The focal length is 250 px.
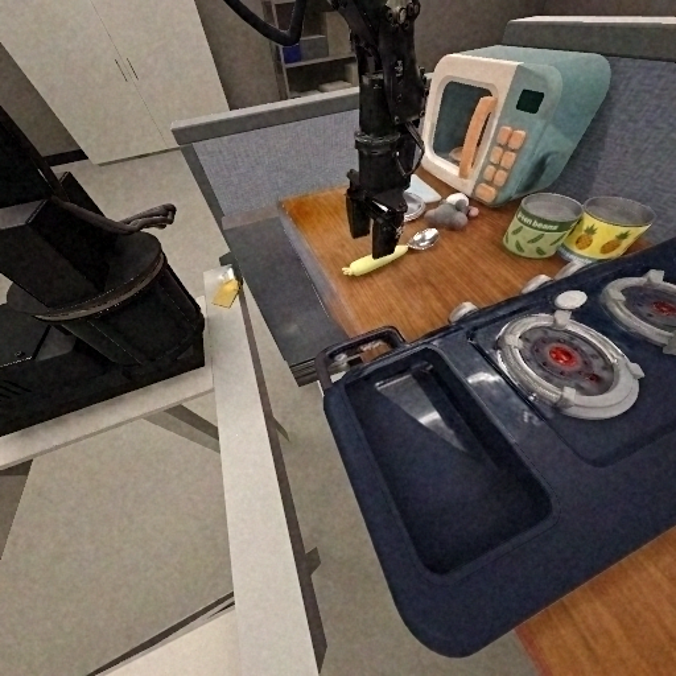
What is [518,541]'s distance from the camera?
0.125m

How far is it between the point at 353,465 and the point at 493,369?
4.79 inches

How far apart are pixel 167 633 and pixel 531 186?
31.08 inches

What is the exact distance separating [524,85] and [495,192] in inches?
4.40

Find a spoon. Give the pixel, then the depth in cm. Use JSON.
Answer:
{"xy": [366, 262], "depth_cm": 31.3}

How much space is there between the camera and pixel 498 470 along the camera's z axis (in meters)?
0.170

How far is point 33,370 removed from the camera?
18.2 cm

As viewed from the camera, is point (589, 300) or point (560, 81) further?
point (560, 81)

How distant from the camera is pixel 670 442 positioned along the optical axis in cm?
14.6

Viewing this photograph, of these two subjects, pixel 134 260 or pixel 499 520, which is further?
pixel 134 260

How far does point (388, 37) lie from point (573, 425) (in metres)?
0.273

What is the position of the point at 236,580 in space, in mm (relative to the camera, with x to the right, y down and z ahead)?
(-64, 154, 158)

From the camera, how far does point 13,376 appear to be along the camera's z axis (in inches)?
7.11

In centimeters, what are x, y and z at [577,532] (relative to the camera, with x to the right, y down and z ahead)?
(12.2, 9.9, 12.6)

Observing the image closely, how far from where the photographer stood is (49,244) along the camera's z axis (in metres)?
0.136

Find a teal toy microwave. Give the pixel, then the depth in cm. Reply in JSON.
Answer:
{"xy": [516, 98], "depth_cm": 30.1}

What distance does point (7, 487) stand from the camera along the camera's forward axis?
0.225m

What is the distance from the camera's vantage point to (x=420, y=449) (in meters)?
0.181

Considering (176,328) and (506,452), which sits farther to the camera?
(176,328)

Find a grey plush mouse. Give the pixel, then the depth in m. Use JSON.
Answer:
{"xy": [457, 202], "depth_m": 0.353}

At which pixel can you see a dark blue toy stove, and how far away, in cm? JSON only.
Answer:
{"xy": [473, 535], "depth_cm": 15.1}
